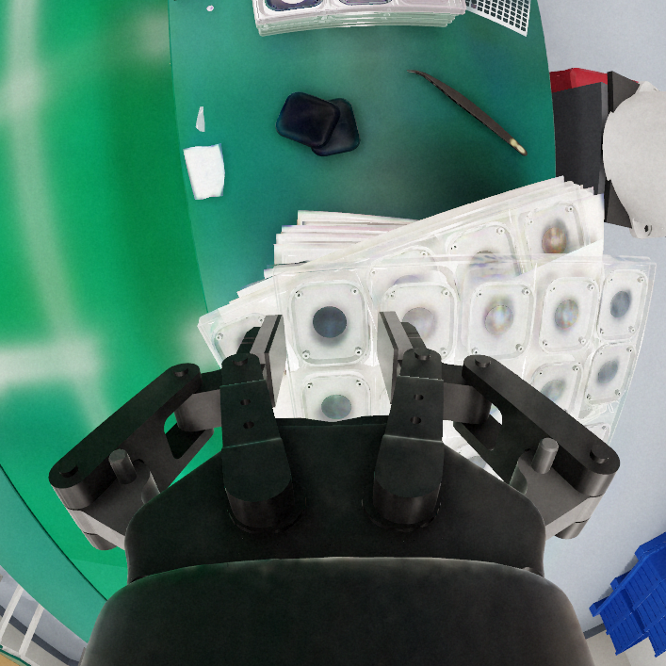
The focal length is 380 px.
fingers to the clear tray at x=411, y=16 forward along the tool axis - 17.0 cm
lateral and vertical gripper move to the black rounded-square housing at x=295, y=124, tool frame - left: 2.7 cm, then up: 10.6 cm
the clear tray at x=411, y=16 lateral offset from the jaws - right: 6.6 cm
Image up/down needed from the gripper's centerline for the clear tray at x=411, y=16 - up
